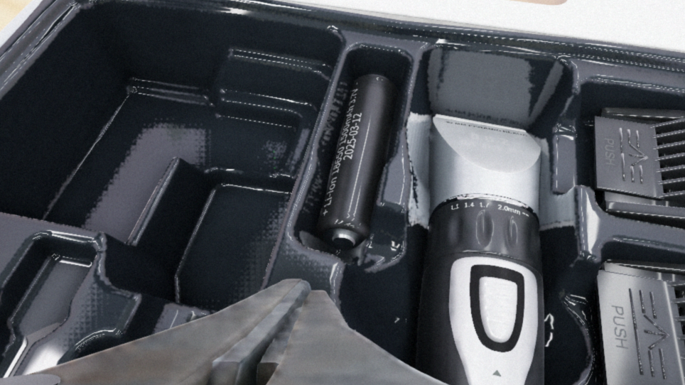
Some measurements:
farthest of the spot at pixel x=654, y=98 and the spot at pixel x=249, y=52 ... The spot at pixel x=249, y=52
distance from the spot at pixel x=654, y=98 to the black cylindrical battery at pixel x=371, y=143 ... 0.099 m
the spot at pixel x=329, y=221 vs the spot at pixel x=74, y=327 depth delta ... 0.027 m
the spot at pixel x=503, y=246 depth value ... 0.137 m
